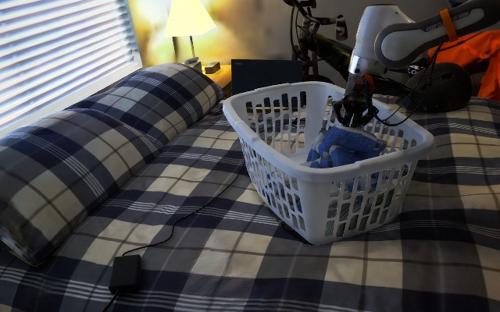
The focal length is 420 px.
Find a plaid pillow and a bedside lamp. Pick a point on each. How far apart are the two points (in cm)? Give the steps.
Plaid pillow: pixel (63, 163), depth ≈ 126.4 cm
Bedside lamp: pixel (194, 17), depth ≈ 247.9 cm
Gap in the image plane ≈ 87.4 cm
Depth gap = 247.9 - 126.4 = 121.5 cm
Distance = sqrt(gap in the image plane^2 + depth gap^2) = sqrt(87.4^2 + 121.5^2) = 149.7 cm
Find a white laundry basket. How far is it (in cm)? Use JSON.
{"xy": [314, 226], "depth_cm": 100.5}
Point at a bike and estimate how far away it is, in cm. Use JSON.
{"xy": [336, 52], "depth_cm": 234.1}
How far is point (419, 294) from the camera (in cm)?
83.7
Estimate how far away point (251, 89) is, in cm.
186.9
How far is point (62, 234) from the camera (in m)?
1.15
